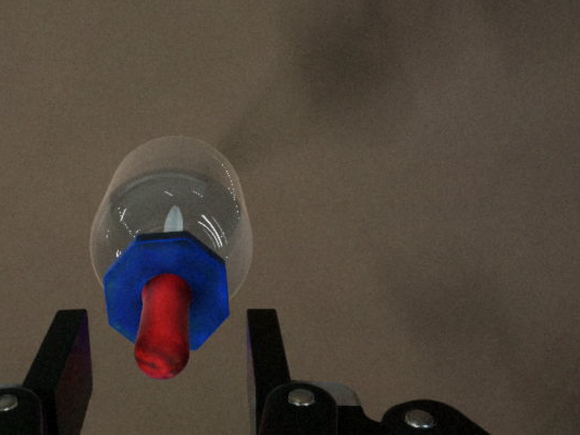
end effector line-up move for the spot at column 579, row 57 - Right: 16.1 cm; up: 5.9 cm.
